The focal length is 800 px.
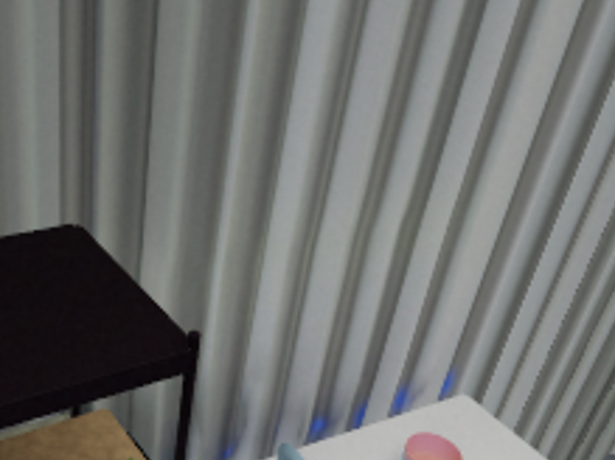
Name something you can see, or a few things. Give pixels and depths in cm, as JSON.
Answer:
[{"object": "metal shelf rack", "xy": [71, 304], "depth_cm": 113.8}, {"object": "wooden cutting board", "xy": [35, 458], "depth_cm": 137.9}, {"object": "pink bowl", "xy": [422, 447], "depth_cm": 208.6}]

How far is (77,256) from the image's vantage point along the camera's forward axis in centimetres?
126.0

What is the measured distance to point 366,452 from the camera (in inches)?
82.27

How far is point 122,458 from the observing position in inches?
56.08

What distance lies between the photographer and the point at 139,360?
104.9 cm

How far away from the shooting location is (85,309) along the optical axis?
1.132 m

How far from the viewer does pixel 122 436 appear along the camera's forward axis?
1.478 meters
